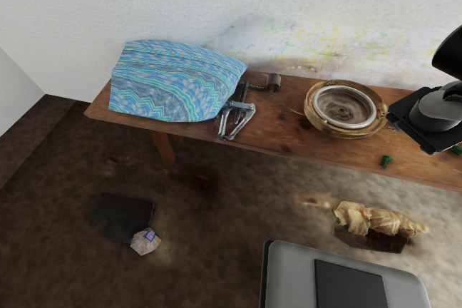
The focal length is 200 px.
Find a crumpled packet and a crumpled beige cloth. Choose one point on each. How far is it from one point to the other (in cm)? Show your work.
Crumpled packet: pixel (145, 244), depth: about 87.4 cm
Crumpled beige cloth: pixel (383, 227), depth: about 83.2 cm
Difference in the image plane: about 102.7 cm
Depth difference = 87.4 - 83.2 = 4.2 cm
Distance = sqrt(difference in the image plane^2 + depth difference^2) = sqrt(102.7^2 + 4.2^2) = 102.8 cm
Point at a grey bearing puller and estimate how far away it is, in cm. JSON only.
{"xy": [232, 105], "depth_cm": 63.3}
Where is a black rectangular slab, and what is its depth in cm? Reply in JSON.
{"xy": [133, 217], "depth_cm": 95.8}
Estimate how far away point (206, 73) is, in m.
0.605
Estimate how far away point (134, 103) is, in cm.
67.0
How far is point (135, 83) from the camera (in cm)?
71.1
